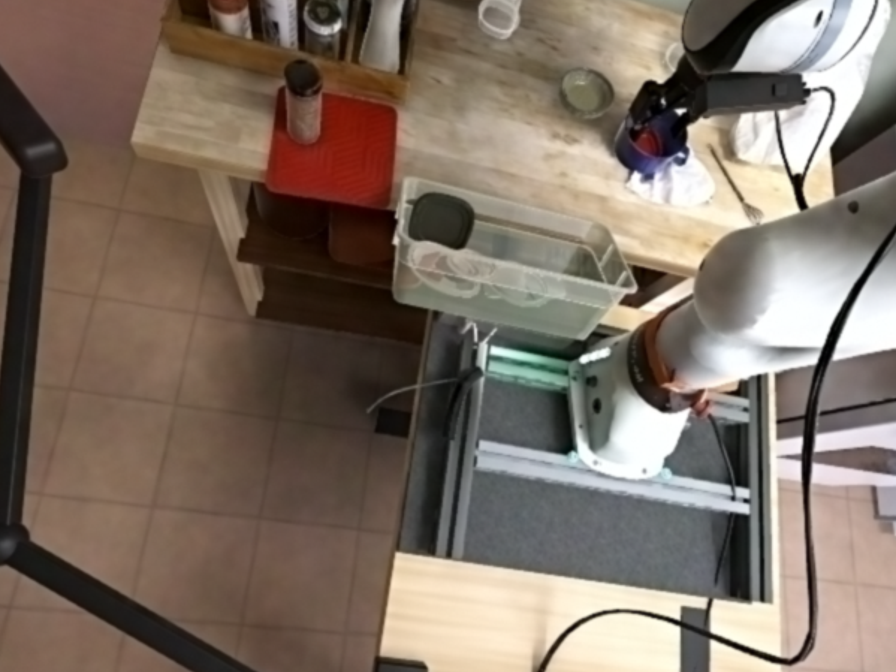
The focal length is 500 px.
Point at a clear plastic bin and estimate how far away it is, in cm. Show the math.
Position in the image: (558, 279)
Edge pixels: (393, 236), (636, 287)
Span in pixels = sqrt((636 - 393)**2 + (287 - 236)**2) = 248 px
Real span ~ 34.8 cm
Distance from the camera = focal length * real span / span in pixels = 500 * 34.8 / 248 = 70.2 cm
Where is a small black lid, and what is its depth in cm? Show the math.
Position in the image: (450, 226)
Edge pixels: (411, 212), (473, 227)
Span in pixels = sqrt((473 - 411)**2 + (227 - 212)**2) = 64 px
Real span ~ 10.1 cm
Distance from the camera = focal length * real span / span in pixels = 500 * 10.1 / 64 = 78.9 cm
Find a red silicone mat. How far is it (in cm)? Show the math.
Position in the image: (338, 175)
Edge pixels: (272, 138), (394, 157)
Span in pixels = sqrt((394 - 272)**2 + (157 - 138)**2) = 123 px
Real span ~ 18.6 cm
Distance from the camera = focal length * real span / span in pixels = 500 * 18.6 / 123 = 75.6 cm
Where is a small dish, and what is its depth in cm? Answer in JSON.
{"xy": [599, 93], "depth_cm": 86.9}
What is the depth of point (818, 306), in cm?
39.7
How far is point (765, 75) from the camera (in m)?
0.648
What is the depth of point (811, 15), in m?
0.505
